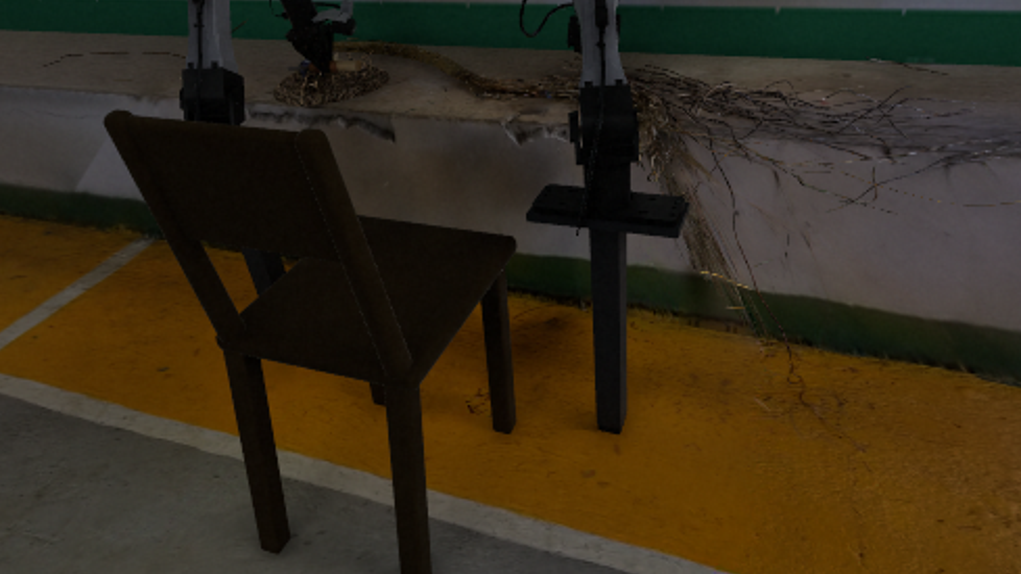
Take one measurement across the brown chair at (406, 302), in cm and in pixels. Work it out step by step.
Real span ≈ 38.6 cm
Edge pixels: (227, 369), (505, 266)
Apparent span = √((505 - 227)² + (369 - 266)²) = 296 px
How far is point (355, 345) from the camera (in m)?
0.870
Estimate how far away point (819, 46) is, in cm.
145.4
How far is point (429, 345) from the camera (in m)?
0.863
